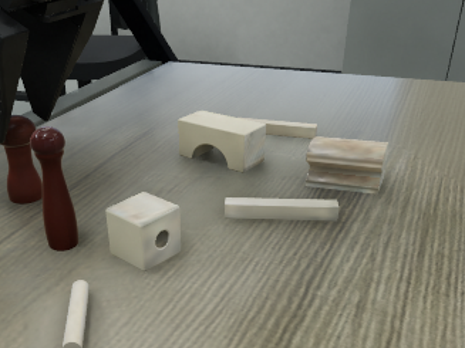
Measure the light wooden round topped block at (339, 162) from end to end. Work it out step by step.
Actual size ~ 5.0 cm
Opposite edges: (305, 159), (383, 168)
Size in the image = sqrt((383 - 305)**2 + (168 - 159)**2) = 79 px
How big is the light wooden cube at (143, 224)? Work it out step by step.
Actual size ~ 4.5 cm
Opposite edges: (140, 193), (149, 269)
Size in the image = sqrt((149 - 140)**2 + (269 - 193)**2) = 77 px
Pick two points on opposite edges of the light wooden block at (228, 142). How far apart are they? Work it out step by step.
Actual size ~ 6.8 cm
Opposite edges: (178, 132), (264, 150)
Size in the image = sqrt((264 - 178)**2 + (150 - 132)**2) = 88 px
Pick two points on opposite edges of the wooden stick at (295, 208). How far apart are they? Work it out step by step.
Actual size ~ 6.8 cm
Opposite edges: (224, 207), (338, 210)
Size in the image = sqrt((338 - 224)**2 + (210 - 207)**2) = 114 px
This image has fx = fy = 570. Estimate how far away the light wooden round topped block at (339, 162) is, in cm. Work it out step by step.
Distance from the camera = focal length * actual size / size in the image = 570 * 5.0 / 79 = 36.1 cm
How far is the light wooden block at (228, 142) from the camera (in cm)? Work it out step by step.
Distance from the camera = focal length * actual size / size in the image = 570 * 6.8 / 88 = 44.0 cm
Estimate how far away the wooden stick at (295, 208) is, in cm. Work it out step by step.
Distance from the camera = focal length * actual size / size in the image = 570 * 6.8 / 114 = 34.0 cm
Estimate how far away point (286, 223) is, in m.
0.35
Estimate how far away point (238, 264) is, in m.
0.31
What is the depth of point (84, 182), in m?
0.41
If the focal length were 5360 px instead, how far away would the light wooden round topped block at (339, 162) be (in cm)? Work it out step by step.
Distance from the camera = focal length * actual size / size in the image = 5360 * 5.0 / 79 = 339.2 cm
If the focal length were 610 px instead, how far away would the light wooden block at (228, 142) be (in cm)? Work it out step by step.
Distance from the camera = focal length * actual size / size in the image = 610 * 6.8 / 88 = 47.1 cm
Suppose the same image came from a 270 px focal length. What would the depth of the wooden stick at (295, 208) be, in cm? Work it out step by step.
Distance from the camera = focal length * actual size / size in the image = 270 * 6.8 / 114 = 16.1 cm
